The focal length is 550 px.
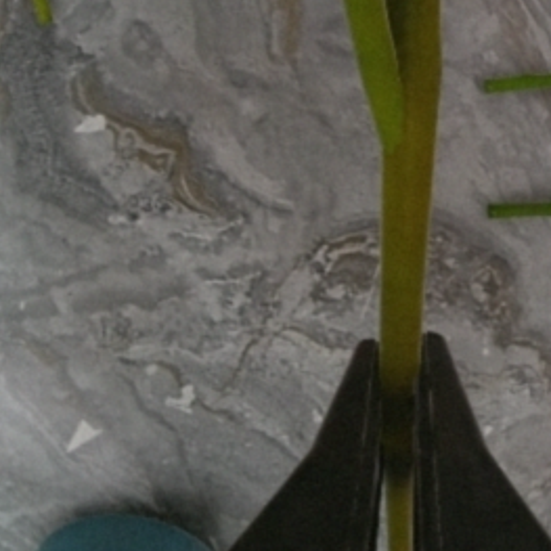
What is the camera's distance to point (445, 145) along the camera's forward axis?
9.25 inches

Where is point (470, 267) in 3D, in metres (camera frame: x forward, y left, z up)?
(0.250, -0.091, 0.002)

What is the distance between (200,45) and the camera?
206 mm

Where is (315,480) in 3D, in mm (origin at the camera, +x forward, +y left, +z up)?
(69, -4, -27)

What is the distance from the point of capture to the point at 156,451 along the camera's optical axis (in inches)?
9.37

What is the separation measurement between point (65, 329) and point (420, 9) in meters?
0.205

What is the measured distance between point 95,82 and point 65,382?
0.403 ft

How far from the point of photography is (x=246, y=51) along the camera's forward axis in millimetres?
210

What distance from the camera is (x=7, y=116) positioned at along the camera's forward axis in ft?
0.647

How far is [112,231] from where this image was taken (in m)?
0.215

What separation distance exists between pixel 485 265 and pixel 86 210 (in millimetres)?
180

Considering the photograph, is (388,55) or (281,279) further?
(281,279)

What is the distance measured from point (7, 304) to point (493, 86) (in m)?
0.233

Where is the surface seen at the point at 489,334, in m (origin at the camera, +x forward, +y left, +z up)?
(0.260, -0.104, -0.032)

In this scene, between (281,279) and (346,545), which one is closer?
(346,545)

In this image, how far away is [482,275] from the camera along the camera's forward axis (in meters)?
0.252

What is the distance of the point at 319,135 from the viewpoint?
0.223 m

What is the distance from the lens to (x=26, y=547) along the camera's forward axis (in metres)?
0.236

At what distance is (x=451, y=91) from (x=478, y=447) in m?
0.200

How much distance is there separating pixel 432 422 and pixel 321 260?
0.162m
